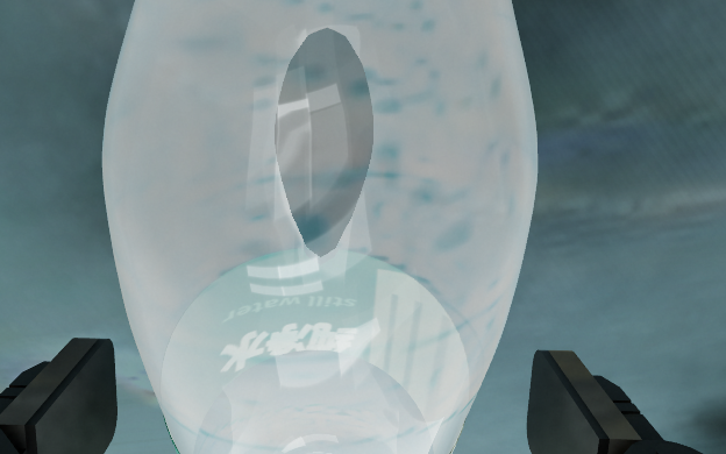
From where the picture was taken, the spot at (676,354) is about eight inches away.
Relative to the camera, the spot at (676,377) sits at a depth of eight inches.
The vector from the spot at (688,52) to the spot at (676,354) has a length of four inches.
